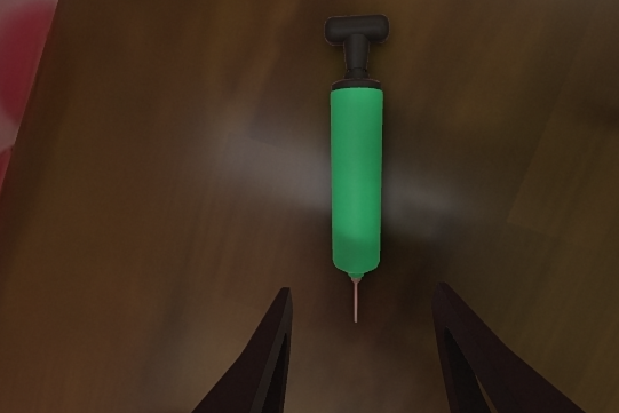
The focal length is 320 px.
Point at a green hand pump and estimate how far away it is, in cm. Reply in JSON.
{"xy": [347, 195], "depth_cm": 17.3}
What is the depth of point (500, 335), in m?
0.203
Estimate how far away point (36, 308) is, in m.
0.241
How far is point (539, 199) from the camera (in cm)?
19.0
